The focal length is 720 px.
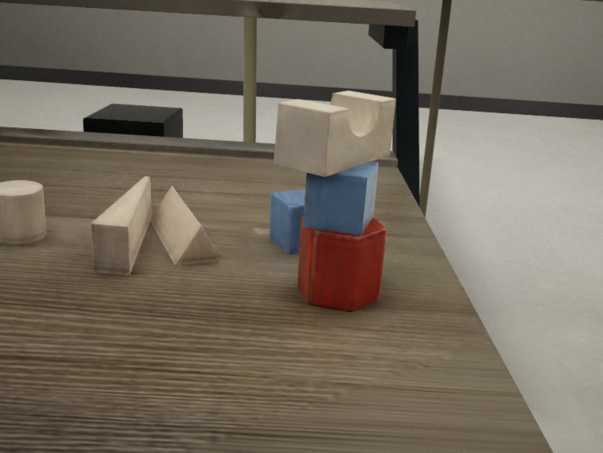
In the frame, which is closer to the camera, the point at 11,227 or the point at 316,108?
the point at 316,108

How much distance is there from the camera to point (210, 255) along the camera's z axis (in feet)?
1.300

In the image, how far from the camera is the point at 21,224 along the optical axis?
403 mm

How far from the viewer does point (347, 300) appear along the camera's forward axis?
34.7 centimetres

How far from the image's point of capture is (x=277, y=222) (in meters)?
0.423

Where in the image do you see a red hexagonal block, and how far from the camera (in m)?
[327,282], 0.347 m

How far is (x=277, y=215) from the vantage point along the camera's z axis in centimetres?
42.2

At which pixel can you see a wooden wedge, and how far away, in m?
(118, 230), 0.366 m

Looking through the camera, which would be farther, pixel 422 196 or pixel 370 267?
pixel 422 196

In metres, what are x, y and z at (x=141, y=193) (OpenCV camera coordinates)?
(-0.093, -0.019, 0.417)

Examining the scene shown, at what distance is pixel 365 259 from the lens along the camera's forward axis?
0.344m

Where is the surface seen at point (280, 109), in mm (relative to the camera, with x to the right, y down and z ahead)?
(-10, -53, 327)

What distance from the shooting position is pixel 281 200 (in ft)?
1.363

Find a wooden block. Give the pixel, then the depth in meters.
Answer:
(341, 136), 0.325 meters

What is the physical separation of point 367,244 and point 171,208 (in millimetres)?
146

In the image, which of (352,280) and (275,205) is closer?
(352,280)

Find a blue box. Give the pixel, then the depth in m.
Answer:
(348, 207), 0.334 m

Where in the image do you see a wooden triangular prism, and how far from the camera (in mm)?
(177, 219), 419 mm

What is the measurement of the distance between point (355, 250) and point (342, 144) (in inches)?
1.98

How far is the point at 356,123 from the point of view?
35.2 cm

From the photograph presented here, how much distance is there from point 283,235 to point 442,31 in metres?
1.674

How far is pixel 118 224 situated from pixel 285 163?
0.097 m
